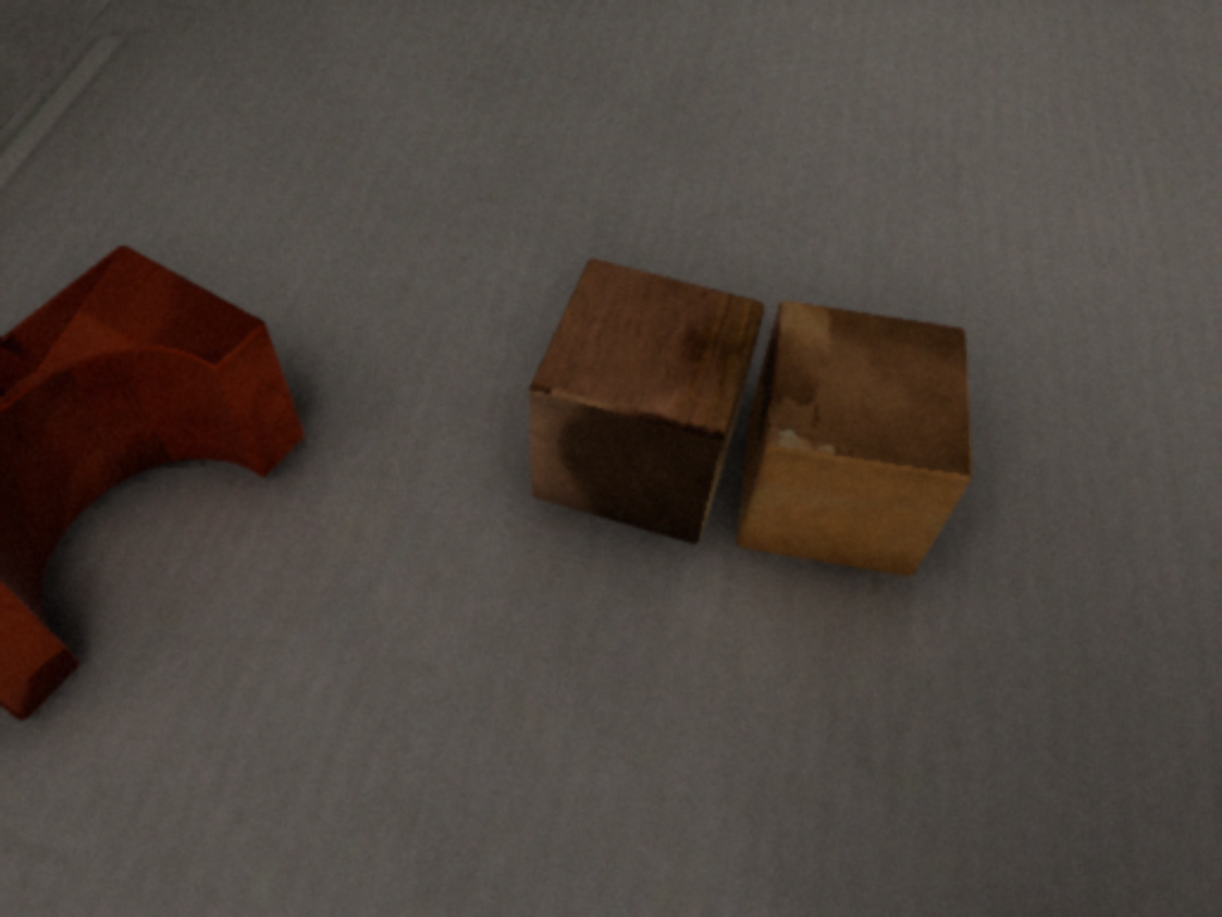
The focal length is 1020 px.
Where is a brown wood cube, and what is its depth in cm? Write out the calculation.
Location: (633, 378)
Edge pixels: (600, 518), (669, 277)
Size in the image = sqrt((669 - 600)^2 + (518 - 277)^2) = 251 px
True size ≈ 4.0 cm
Depth = focal length * true size / size in the image = 1020 * 4.0 / 251 = 16.3 cm
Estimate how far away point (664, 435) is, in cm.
14.5
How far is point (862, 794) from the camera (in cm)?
14.5
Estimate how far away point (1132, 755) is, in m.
0.150
